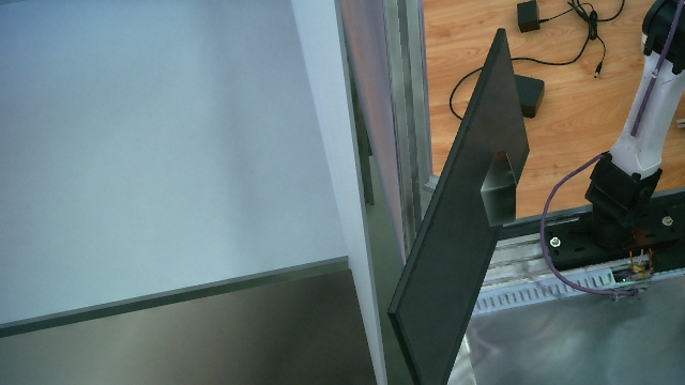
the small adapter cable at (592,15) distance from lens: 2.5m
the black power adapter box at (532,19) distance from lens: 2.5m
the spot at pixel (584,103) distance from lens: 2.4m
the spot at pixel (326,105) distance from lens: 2.0m
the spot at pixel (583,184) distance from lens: 2.3m
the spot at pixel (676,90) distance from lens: 2.0m
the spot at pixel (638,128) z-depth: 2.1m
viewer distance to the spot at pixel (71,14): 2.7m
